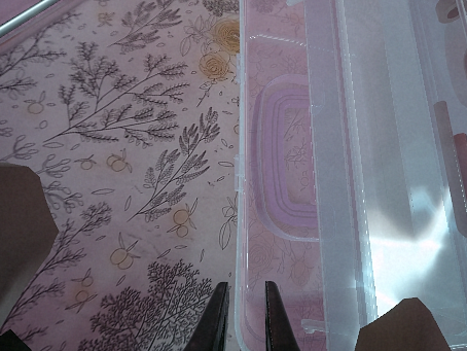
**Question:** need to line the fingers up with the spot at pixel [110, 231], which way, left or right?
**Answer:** Left

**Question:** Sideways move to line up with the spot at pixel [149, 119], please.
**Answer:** 8.2 cm left

